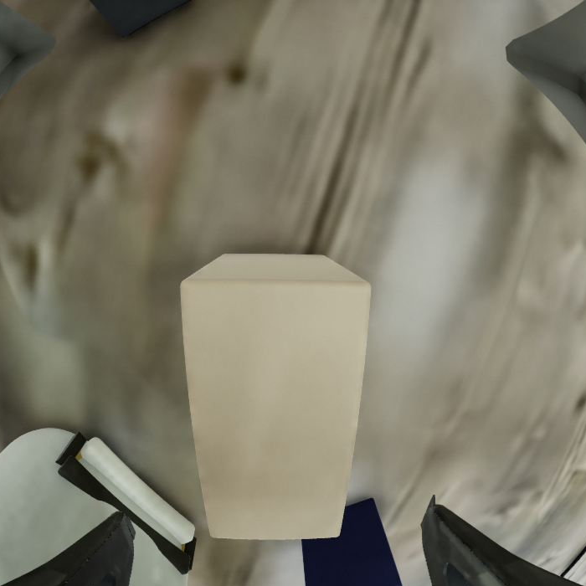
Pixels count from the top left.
Find the true width of the tan box at column 314, row 315.
Answer: roughly 56 mm
The tan box at column 314, row 315 from the navy box at column 340, row 573, distance?
Answer: roughly 186 mm
How far into the scene is the navy box at column 340, row 573, counting from the camera?
Answer: roughly 180 mm
